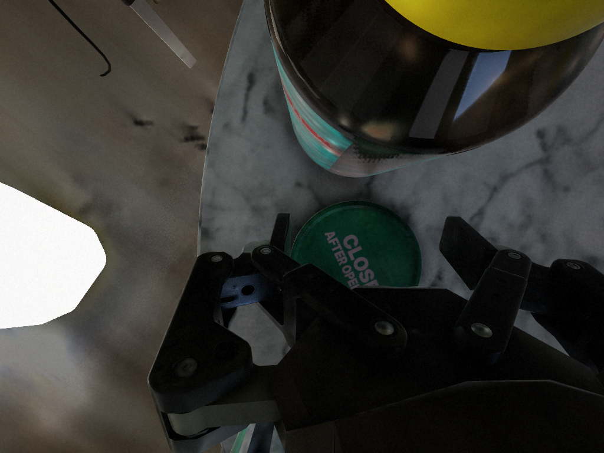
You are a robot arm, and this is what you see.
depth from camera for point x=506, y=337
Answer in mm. 74 millimeters
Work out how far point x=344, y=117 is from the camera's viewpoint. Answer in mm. 67 millimeters
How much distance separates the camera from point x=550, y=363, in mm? 74 millimeters
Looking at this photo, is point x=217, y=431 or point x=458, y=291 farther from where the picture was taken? point x=458, y=291
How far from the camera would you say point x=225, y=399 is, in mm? 71 millimeters
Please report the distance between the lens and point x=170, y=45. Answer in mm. 420 millimeters
